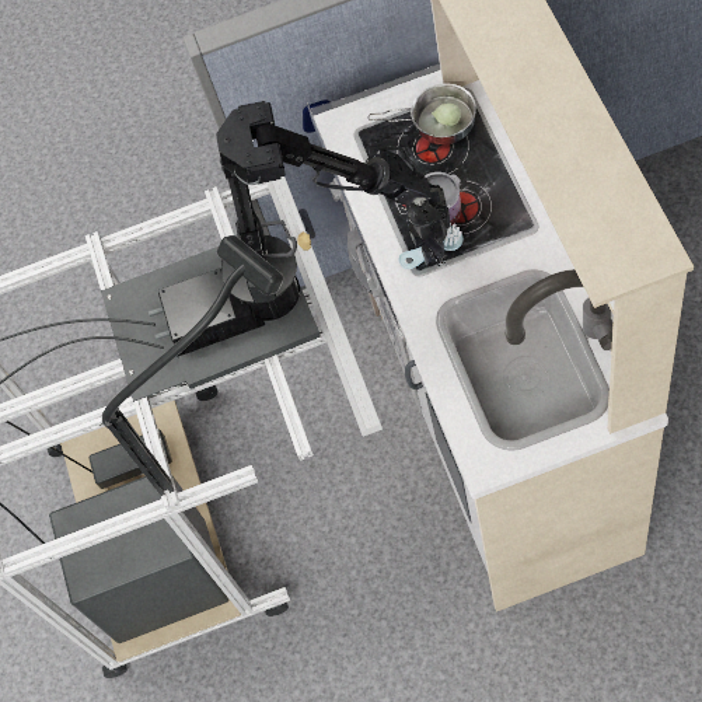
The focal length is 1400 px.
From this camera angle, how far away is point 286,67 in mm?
2151

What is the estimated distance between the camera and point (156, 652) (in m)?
2.49

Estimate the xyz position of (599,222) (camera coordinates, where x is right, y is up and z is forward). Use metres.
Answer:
(0.269, 0.141, 1.516)

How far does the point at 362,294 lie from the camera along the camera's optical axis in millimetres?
2732

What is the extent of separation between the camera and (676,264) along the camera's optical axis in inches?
58.35

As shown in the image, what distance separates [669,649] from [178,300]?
1.04 metres

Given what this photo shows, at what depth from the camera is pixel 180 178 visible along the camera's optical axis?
9.537ft

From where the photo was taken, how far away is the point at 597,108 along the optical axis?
157.7cm

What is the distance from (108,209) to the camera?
2.90 meters

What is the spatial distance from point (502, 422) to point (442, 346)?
0.443 ft

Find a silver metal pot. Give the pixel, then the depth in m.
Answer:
(460, 131), 2.062 m

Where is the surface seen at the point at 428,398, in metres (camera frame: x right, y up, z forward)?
(0.113, -0.069, 2.068)

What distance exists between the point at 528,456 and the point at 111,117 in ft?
4.93

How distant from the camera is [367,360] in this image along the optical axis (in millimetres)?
2671
